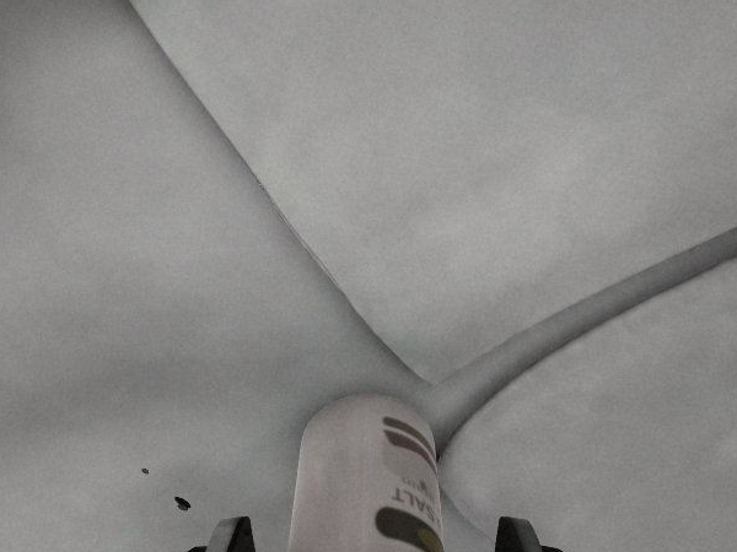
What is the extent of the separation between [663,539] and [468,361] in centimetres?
10.7

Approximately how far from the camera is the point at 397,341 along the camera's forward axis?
4.83 inches

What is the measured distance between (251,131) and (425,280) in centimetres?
5.4

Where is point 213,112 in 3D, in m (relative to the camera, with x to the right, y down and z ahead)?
(-0.034, -0.036, 0.101)

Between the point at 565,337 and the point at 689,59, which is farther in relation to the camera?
the point at 565,337

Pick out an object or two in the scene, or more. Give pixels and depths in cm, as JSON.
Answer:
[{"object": "small bottle", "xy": [365, 479], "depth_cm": 11.0}]

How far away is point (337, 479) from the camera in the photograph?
0.366 feet

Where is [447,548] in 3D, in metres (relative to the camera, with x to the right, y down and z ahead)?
(0.029, 0.101, 0.166)

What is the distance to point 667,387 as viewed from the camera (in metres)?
0.131

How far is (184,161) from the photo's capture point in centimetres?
11.2

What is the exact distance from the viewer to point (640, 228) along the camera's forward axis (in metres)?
0.109

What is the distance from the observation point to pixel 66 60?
0.340 ft

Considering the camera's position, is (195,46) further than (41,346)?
No

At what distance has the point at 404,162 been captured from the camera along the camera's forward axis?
0.342ft

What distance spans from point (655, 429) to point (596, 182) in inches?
3.27

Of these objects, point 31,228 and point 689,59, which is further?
point 31,228

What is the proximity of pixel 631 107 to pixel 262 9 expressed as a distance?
81 mm

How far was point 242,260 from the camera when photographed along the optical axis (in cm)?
12.2
